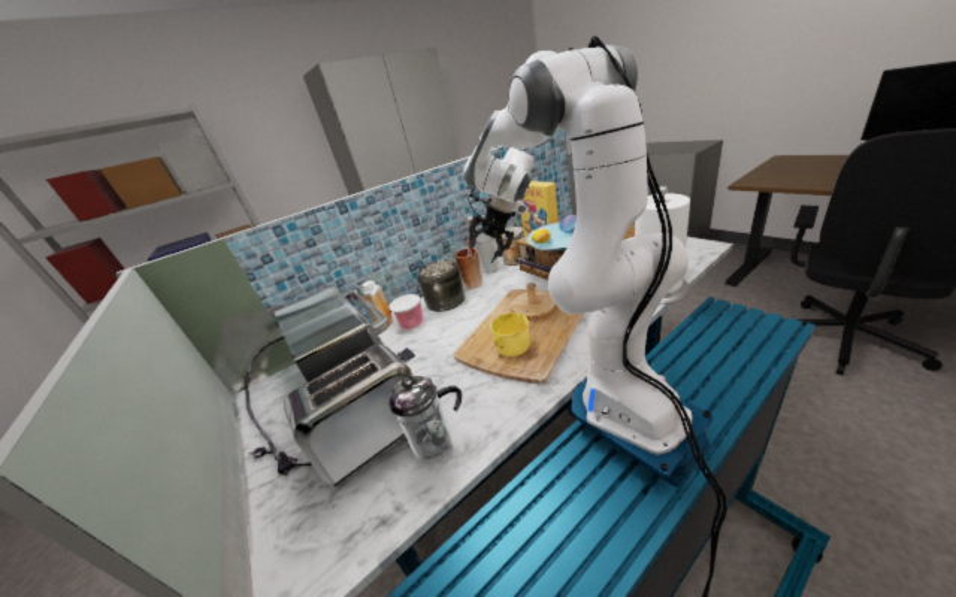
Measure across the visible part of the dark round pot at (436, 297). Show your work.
Actual size ≈ 15.5 cm
Edge pixels: (421, 291), (462, 282)
Size in the image = √((462 - 421)² + (291 - 282)²) = 42 px
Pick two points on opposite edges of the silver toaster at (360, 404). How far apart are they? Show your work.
Actual size ≈ 22.7 cm
Edge pixels: (333, 367), (390, 447)
Size in the image = √((390 - 333)² + (447 - 367)²) = 98 px
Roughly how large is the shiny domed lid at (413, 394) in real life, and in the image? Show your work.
Actual size ≈ 9.8 cm
Edge pixels: (394, 414), (430, 378)
Size in the image = √((430 - 394)² + (414 - 378)²) = 51 px
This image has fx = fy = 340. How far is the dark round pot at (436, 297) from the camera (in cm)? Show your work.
Depth = focal length × actual size / size in the image = 340 × 15.5 / 42 = 125.5 cm
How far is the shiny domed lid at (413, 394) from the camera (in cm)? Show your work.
Depth = focal length × actual size / size in the image = 340 × 9.8 / 51 = 65.3 cm
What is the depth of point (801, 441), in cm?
147.4
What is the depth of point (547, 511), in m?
0.68
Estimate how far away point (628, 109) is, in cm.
48.8
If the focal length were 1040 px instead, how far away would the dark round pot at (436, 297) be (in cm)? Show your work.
Depth = focal length × actual size / size in the image = 1040 × 15.5 / 42 = 383.8 cm
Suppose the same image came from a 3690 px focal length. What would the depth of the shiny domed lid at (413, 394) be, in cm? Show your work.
Depth = focal length × actual size / size in the image = 3690 × 9.8 / 51 = 709.1 cm
